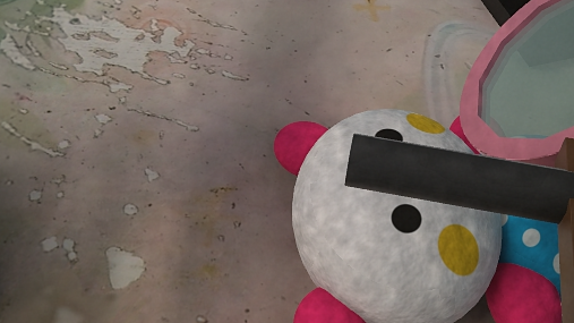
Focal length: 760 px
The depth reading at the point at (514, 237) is 32 centimetres.
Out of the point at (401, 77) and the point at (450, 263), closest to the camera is the point at (450, 263).
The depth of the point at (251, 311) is 34 centimetres.
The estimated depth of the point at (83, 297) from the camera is 34 centimetres.
